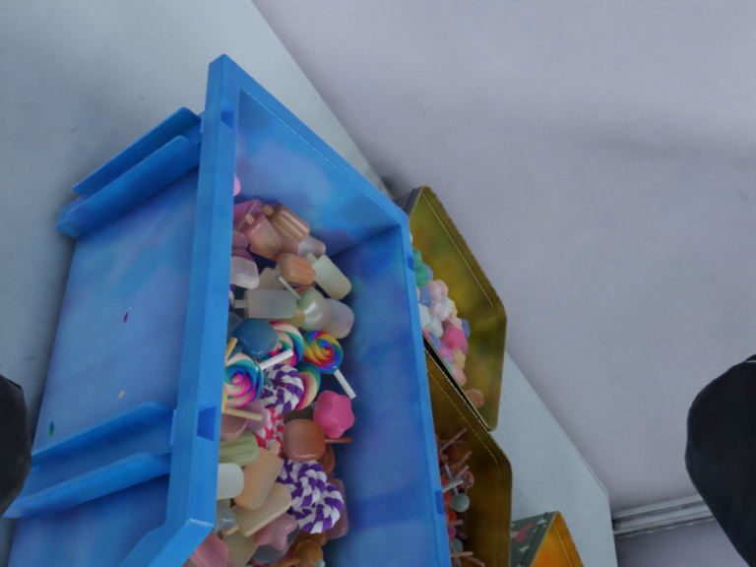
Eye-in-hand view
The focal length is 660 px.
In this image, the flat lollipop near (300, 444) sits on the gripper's left.
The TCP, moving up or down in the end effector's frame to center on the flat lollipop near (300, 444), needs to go 12.9 cm down.
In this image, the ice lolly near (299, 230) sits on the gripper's left.
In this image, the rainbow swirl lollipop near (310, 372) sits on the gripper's left.
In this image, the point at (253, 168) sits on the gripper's left.
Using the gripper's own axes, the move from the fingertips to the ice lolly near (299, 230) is 4.0 cm left, 4.6 cm down and 27.8 cm forward.
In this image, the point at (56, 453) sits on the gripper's left.
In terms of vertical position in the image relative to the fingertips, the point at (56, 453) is further down.
